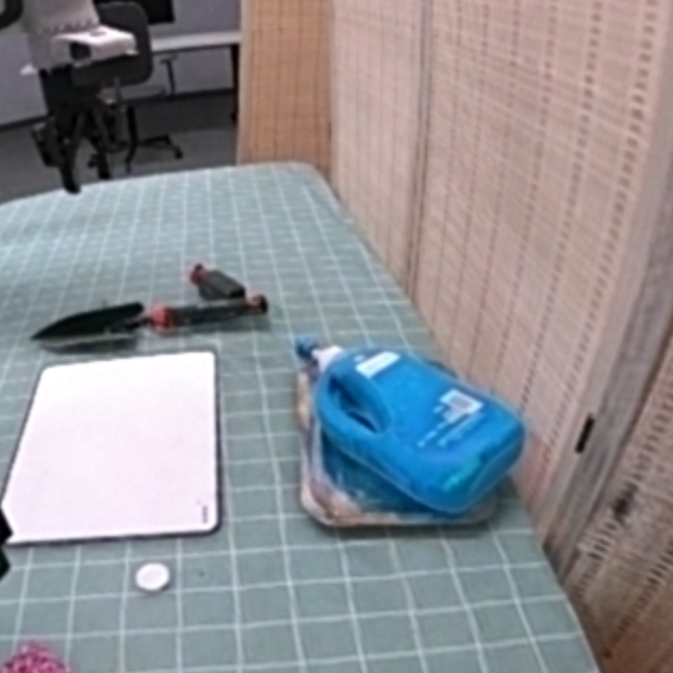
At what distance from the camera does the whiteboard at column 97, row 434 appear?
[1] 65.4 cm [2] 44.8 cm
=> 1
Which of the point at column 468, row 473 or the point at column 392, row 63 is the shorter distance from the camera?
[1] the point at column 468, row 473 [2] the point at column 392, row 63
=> 1
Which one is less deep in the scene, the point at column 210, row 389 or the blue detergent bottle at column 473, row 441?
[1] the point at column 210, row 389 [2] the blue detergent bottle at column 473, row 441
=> 2
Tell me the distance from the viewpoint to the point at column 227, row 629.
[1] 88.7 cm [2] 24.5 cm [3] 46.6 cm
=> 3
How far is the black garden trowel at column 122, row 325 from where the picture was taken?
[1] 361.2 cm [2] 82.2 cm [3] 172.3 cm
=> 2
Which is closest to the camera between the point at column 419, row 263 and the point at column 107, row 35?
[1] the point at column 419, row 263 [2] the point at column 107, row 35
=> 2
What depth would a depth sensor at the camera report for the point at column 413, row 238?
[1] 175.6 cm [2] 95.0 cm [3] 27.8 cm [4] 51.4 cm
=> 2
